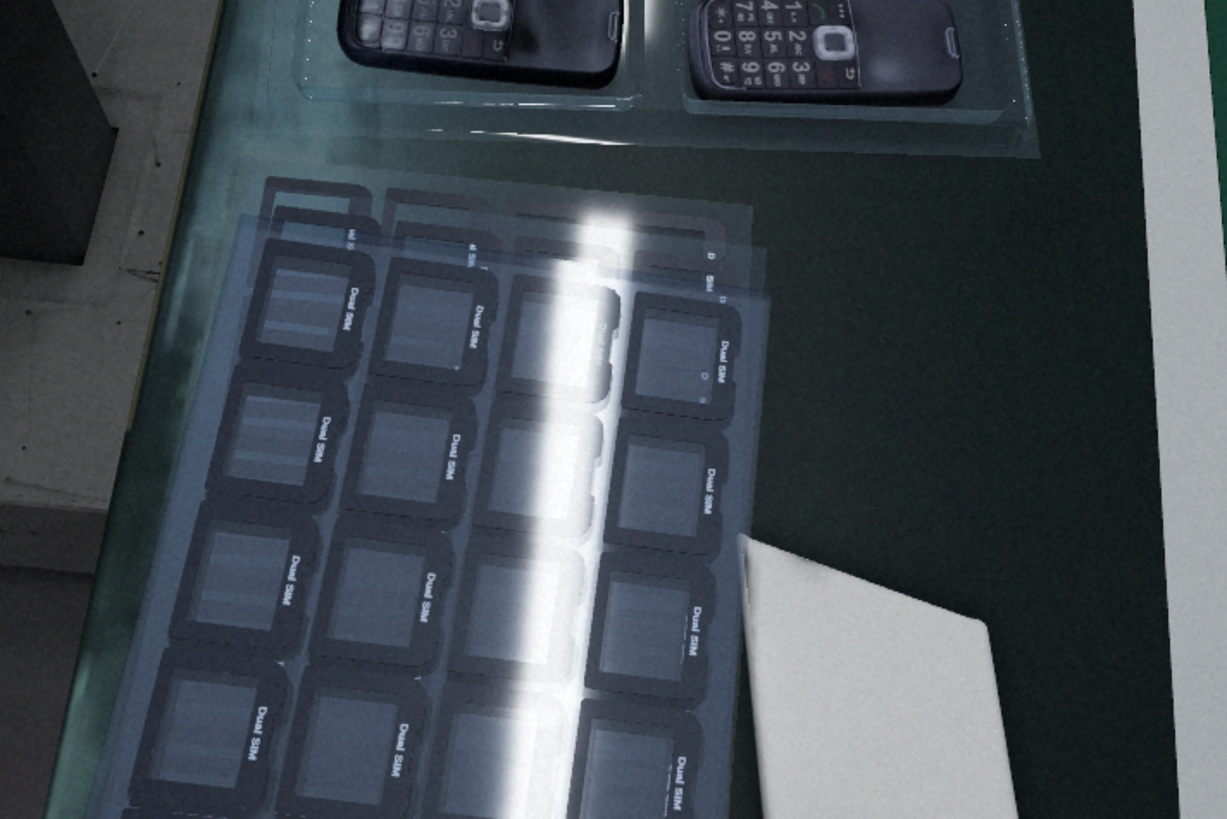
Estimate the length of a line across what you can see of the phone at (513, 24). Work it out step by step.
Real size ≈ 12.0 cm
Endpoints: (339, 6), (621, 36)
Apparent size = √((621 - 339)² + (36 - 6)²) = 284 px
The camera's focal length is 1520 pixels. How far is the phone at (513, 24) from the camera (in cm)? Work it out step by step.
Depth = focal length × real size / apparent size = 1520 × 12.0 / 284 = 64.2 cm
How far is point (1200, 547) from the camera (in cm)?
61.1
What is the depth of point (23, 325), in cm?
112.3
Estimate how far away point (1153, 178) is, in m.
0.680
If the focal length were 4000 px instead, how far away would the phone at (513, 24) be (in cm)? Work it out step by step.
Depth = focal length × real size / apparent size = 4000 × 12.0 / 284 = 169.0 cm
